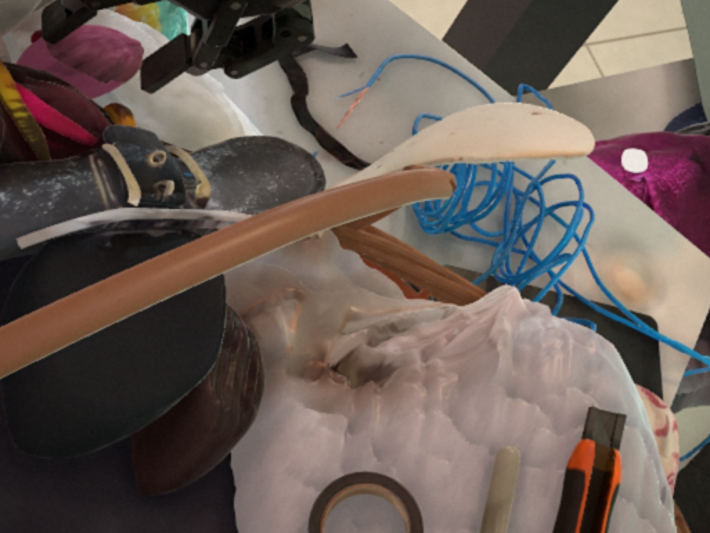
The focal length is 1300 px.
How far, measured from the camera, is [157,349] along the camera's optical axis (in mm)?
621

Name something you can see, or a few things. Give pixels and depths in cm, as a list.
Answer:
- wicker basket [230, 247]: 50.6 cm
- black strip [332, 148]: 101.4 cm

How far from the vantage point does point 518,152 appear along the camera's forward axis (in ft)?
2.228

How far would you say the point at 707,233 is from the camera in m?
1.353

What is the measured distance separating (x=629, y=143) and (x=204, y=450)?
0.867 metres

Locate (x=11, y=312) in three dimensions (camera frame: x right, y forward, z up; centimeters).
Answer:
(-16.5, 62.1, -2.2)

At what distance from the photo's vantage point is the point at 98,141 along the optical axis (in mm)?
681

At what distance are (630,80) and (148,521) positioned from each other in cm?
127.2

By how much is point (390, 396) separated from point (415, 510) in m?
0.072

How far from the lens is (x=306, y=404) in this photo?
2.164ft

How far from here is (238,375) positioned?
64.2 centimetres

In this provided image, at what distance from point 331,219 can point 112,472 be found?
0.197 metres

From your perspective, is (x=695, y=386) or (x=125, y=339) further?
(x=695, y=386)

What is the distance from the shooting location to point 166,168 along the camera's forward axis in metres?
0.672

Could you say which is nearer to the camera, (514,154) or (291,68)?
(514,154)

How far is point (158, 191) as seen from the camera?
0.658 metres

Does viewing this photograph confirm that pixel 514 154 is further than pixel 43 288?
Yes

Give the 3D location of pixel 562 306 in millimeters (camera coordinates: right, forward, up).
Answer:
(161, 1011, -31)
